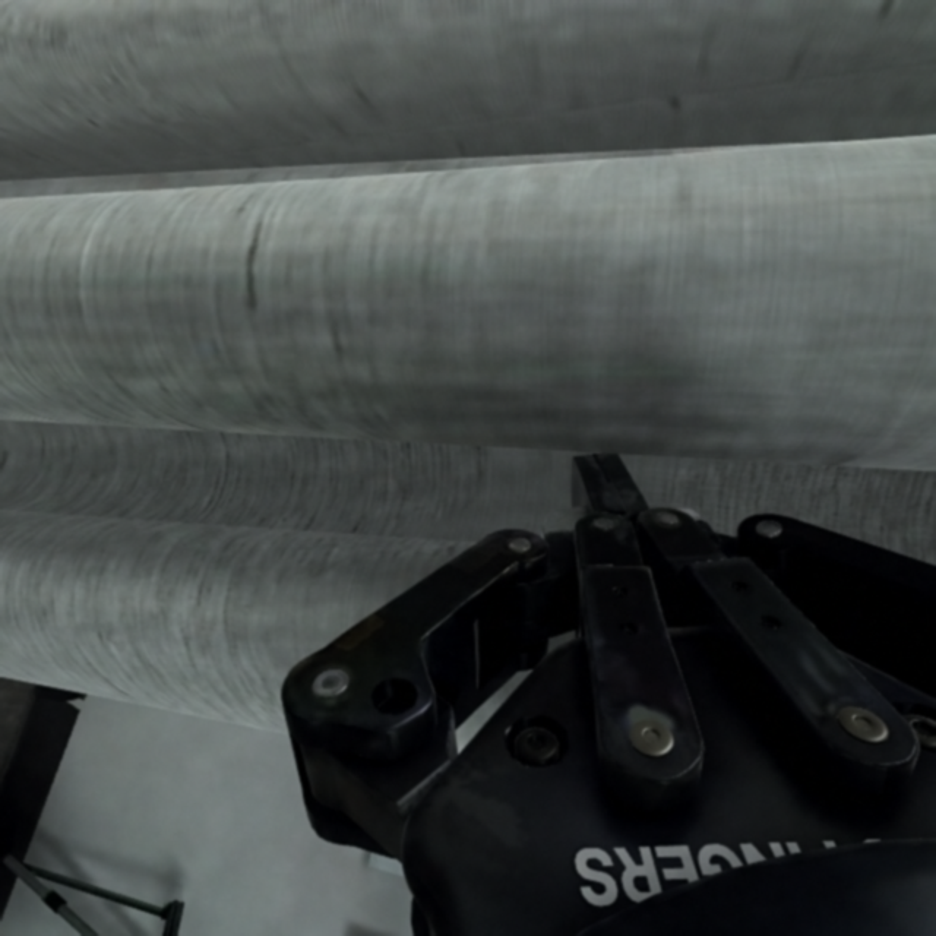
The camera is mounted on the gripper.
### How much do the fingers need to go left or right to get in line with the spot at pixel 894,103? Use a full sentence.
The arm's lateral step to align the jaws with the spot at pixel 894,103 is 5 inches to the right.

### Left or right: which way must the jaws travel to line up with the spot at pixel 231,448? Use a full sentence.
The lateral correction needed for the spot at pixel 231,448 is to the left.

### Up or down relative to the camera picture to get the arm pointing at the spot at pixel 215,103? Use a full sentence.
As shown by the wrist cam, the gripper reaches the spot at pixel 215,103 in aim by moving up.

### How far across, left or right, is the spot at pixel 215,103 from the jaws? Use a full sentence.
Laterally, the spot at pixel 215,103 lies away from the gripper tips by 6 inches to the left.

